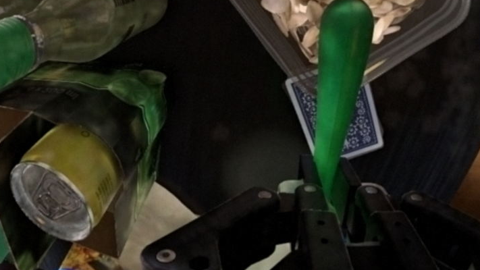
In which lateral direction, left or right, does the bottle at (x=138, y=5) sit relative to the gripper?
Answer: left
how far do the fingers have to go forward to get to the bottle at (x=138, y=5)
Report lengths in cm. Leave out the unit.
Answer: 3.5
